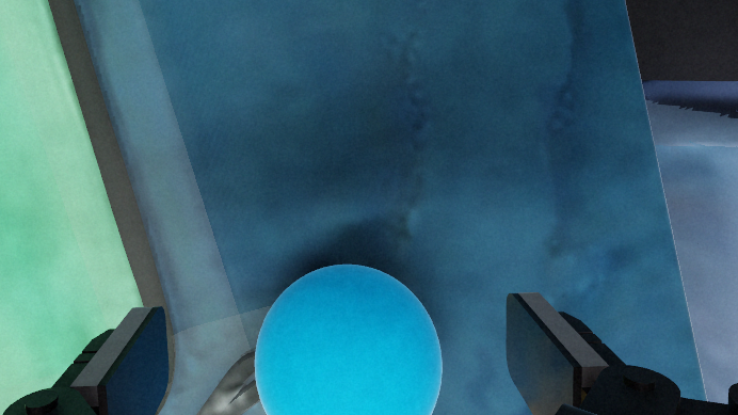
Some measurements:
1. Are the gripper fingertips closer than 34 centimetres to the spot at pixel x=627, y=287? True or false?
True.
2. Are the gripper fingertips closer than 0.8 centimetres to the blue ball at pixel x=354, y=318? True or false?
False.
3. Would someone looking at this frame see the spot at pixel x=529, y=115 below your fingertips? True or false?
False.
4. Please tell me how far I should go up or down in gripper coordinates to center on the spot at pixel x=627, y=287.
Down by 2.0 centimetres.
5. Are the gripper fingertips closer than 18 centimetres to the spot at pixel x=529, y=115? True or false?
True.
